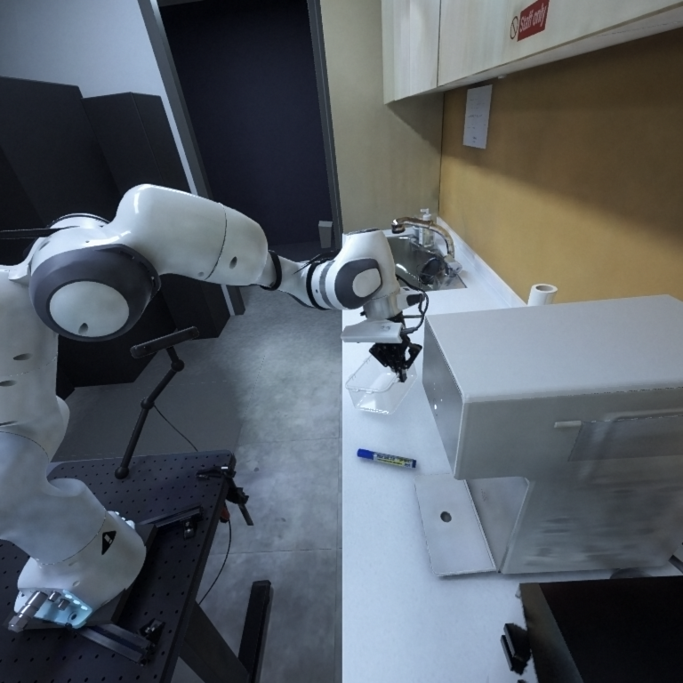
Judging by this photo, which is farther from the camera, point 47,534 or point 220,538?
point 220,538

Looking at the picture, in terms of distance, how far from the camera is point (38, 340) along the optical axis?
16.21 inches

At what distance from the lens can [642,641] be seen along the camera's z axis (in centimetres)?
22.3

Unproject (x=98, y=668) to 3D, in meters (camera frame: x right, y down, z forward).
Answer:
(-0.416, 0.559, 0.588)

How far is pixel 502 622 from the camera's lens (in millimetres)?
493

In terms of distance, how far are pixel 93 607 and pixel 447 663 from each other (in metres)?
0.61

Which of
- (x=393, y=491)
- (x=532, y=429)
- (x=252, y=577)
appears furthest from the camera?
(x=252, y=577)

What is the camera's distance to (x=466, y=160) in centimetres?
160.1

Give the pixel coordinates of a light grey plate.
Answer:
(437, 494)

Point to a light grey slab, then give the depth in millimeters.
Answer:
[470,571], 532 millimeters

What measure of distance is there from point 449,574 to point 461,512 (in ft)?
0.34

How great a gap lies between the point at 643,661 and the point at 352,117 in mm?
2213

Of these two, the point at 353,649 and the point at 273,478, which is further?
the point at 273,478

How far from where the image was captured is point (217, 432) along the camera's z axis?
80.56 inches

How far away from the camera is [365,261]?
0.63m

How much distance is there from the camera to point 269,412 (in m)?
2.15

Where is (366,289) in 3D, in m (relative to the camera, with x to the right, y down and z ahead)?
(0.046, -0.095, 0.629)

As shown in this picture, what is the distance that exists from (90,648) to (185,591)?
0.17 metres

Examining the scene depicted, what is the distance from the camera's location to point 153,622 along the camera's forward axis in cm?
63.0
